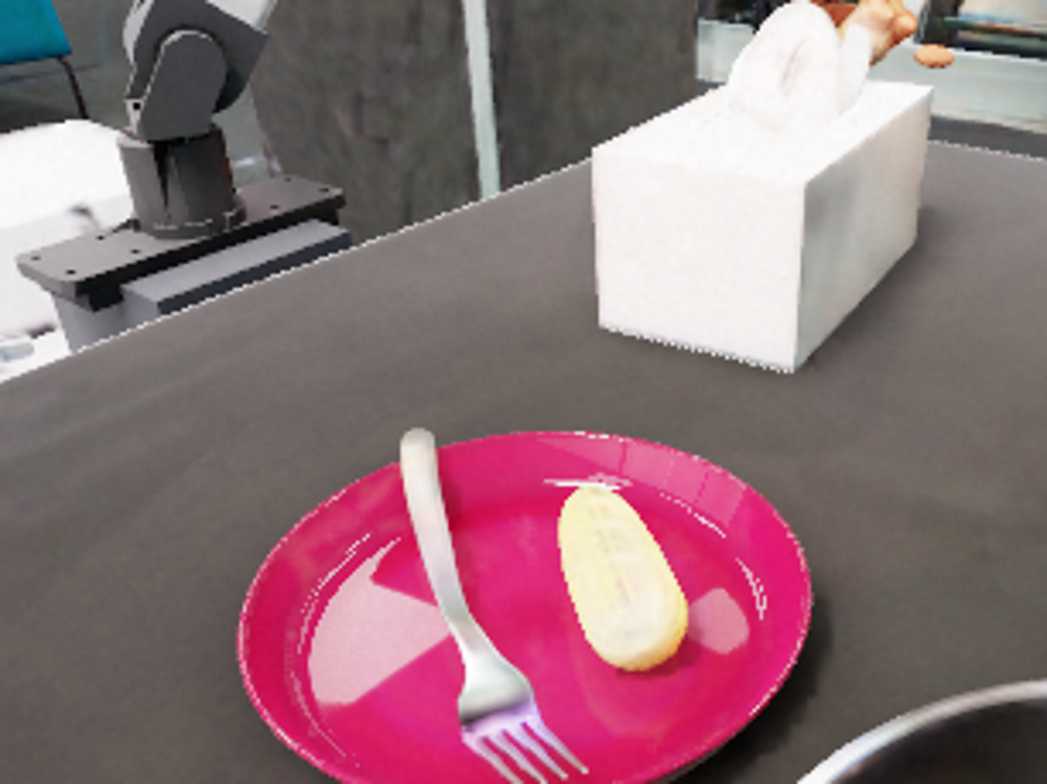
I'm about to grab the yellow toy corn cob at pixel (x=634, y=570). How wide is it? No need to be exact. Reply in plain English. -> Width-wise, the yellow toy corn cob at pixel (x=634, y=570) comes in at 3 cm.
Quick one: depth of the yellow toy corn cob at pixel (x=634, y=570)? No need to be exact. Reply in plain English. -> The yellow toy corn cob at pixel (x=634, y=570) sits 33 cm from the camera.
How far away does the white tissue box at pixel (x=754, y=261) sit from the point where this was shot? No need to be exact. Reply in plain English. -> From the viewpoint of this photo, the white tissue box at pixel (x=754, y=261) is 50 cm away.
